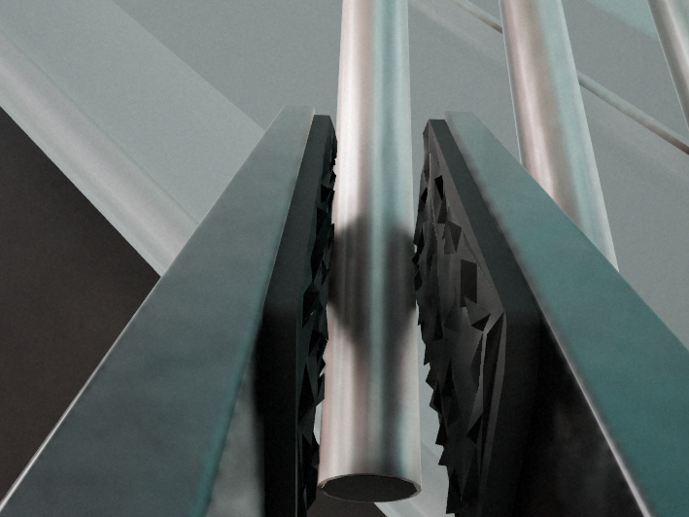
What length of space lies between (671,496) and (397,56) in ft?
0.304

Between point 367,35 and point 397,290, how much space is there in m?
0.047

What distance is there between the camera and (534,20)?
0.124 meters

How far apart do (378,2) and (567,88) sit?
0.034 meters

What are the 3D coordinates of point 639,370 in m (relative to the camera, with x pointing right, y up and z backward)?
(0.014, -0.006, -0.034)

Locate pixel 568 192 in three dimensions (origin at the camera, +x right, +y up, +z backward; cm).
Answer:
(3.3, 1.0, -10.3)

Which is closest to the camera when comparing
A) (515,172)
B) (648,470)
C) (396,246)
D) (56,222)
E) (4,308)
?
(648,470)

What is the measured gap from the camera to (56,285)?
0.253 m

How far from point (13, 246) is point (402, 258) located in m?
0.218

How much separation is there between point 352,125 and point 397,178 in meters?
0.012

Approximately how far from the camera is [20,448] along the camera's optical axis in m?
0.220

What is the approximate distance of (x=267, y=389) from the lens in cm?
4.2

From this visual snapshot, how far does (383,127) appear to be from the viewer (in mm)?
100

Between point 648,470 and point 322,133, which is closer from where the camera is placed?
point 648,470

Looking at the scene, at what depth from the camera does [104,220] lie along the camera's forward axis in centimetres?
27.0

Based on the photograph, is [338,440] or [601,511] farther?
[338,440]

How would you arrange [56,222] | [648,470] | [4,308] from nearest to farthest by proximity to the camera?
1. [648,470]
2. [4,308]
3. [56,222]

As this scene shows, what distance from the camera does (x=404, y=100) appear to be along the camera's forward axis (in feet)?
0.346

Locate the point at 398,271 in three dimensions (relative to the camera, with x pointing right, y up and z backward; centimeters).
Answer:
(0.7, -0.2, -8.7)

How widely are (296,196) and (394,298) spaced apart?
30mm

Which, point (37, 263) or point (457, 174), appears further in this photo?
point (37, 263)

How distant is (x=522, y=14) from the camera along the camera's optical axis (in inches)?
5.00

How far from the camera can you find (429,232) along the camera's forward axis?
7.6 cm
